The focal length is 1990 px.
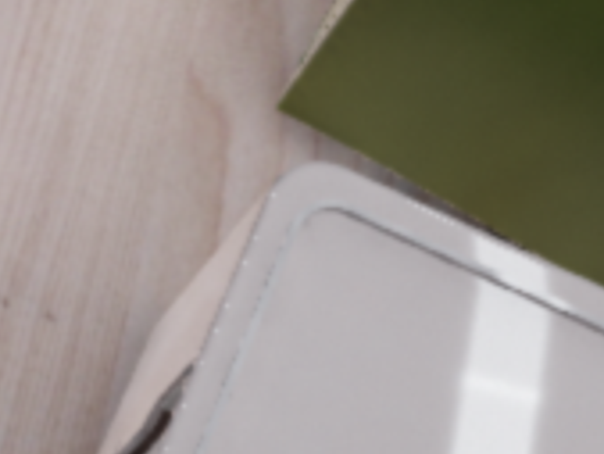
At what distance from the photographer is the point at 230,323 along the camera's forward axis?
36.0 centimetres

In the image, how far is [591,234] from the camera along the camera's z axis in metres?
0.480

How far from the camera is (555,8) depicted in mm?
404

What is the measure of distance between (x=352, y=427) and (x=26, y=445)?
0.121 meters

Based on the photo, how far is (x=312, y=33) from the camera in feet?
1.672

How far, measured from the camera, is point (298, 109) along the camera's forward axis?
1.611 ft

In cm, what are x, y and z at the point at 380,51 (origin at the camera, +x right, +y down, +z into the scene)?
(1.8, -4.0, 45.0)

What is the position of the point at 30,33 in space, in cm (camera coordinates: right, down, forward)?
(-6.7, -4.7, 48.8)

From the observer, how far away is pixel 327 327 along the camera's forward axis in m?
0.364

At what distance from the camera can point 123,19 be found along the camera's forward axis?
496 millimetres

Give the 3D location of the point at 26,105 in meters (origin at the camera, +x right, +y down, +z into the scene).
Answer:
(-0.066, -0.029, 0.482)

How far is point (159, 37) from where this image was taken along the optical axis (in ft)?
1.631

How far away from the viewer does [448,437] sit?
0.364m
